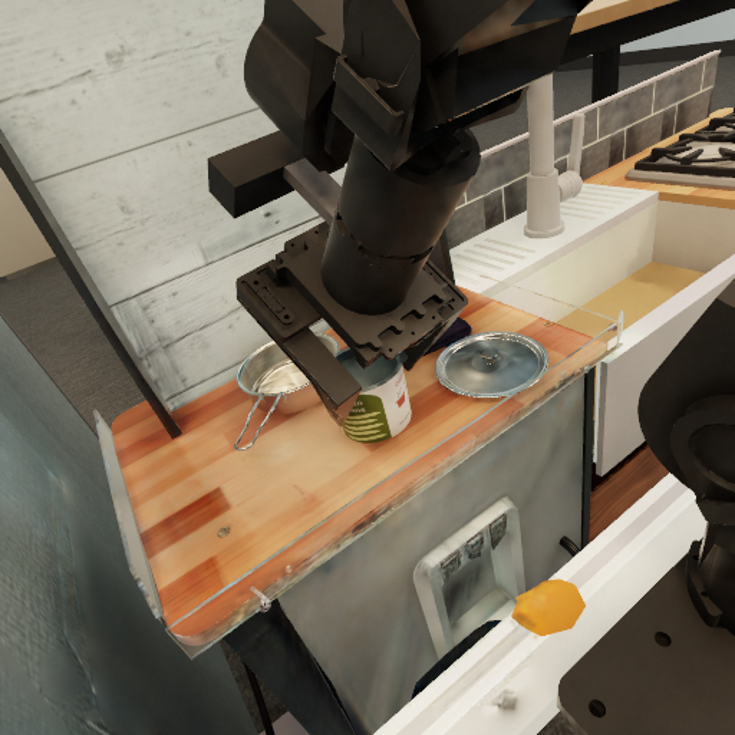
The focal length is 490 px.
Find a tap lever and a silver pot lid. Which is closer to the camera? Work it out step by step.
Tap lever: at (574, 157), depth: about 59.9 cm
Silver pot lid: at (484, 372), depth: about 41.5 cm
Comparison: 41.5 < 59.9
Closer to the camera: silver pot lid
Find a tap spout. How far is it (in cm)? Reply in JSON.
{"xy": [536, 111], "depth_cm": 53.7}
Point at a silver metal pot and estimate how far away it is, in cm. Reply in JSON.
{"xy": [277, 373], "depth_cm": 49.5}
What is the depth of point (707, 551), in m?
0.201
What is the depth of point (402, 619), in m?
0.433
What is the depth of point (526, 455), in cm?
43.8
